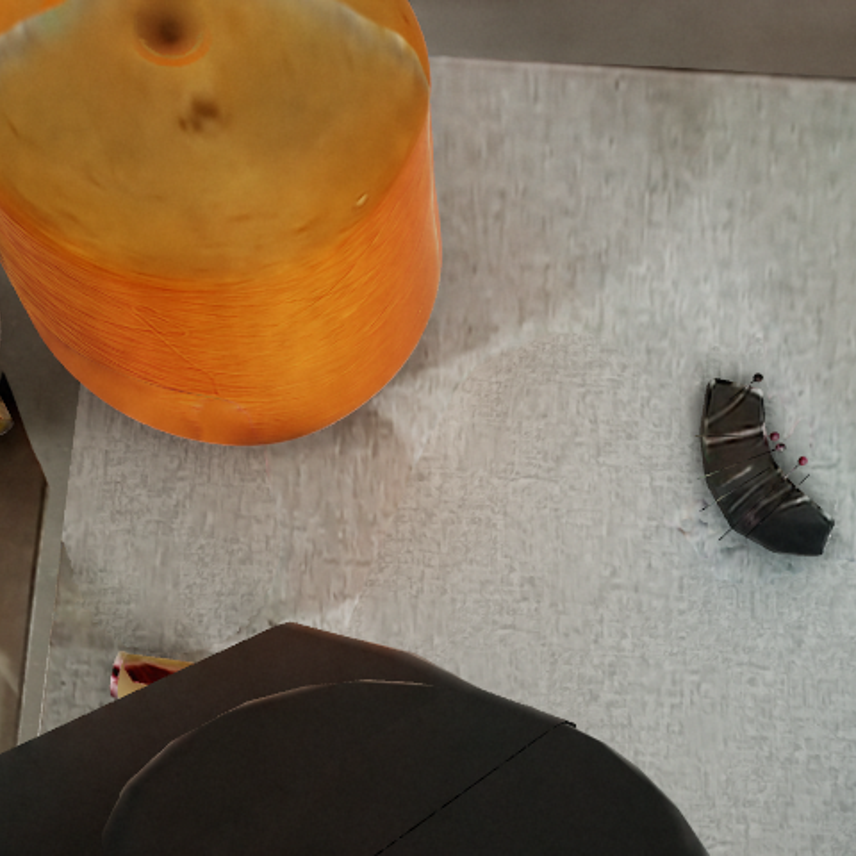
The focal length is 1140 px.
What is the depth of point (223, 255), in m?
0.30
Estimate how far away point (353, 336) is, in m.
0.37
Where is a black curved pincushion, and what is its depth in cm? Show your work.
Pixel: (730, 459)
Opposite edges: (706, 387), (788, 554)
Size in pixels = √((788 - 706)² + (554 - 387)²) = 186 px
Physical size ≈ 7.3 cm
Distance from the camera = focal length × physical size / size in pixels = 1140 × 7.3 / 186 = 44.7 cm
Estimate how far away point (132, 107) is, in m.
0.29
